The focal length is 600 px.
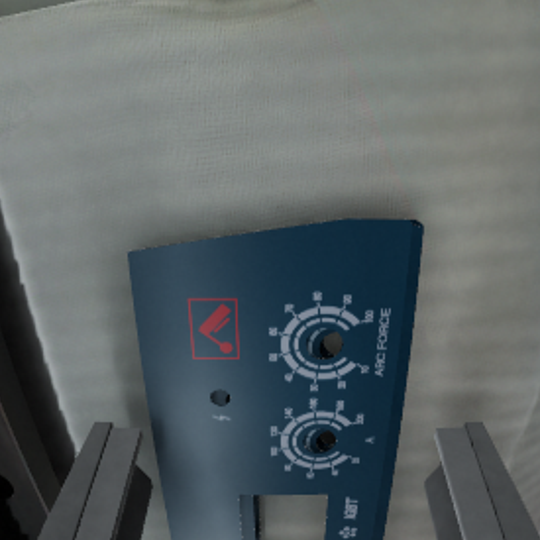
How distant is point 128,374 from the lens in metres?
0.155

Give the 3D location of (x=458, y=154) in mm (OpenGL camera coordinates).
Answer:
(41, 26, -125)

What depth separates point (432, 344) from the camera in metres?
0.150

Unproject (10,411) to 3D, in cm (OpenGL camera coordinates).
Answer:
(-6.5, -3.5, -13.7)

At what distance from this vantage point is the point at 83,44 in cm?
11.0

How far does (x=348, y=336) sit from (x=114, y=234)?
5.9 cm

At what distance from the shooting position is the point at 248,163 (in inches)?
4.97

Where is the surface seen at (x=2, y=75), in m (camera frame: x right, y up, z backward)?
(-0.056, 0.041, -0.112)

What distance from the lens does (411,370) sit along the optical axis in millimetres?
155

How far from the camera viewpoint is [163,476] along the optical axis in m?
0.159

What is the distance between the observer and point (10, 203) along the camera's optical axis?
128 mm

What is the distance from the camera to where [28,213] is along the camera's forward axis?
0.129 m

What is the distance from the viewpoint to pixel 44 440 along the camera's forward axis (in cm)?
16.6
